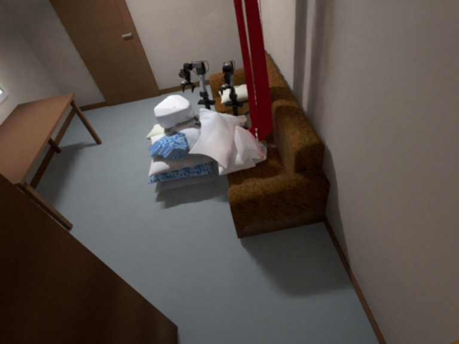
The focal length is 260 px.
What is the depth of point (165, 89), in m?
4.298
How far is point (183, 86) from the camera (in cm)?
269.1
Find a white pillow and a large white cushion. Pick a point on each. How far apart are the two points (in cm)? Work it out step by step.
White pillow: at (215, 139), depth ≈ 238.1 cm
Large white cushion: at (174, 114), depth ≈ 257.0 cm
Offset across the image ≈ 49.3 cm
Depth offset = 257.0 − 238.1 = 18.9 cm
Distance = √(offset across the image² + depth offset²) = √(49.3² + 18.9²) = 52.8 cm
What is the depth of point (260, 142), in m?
2.621
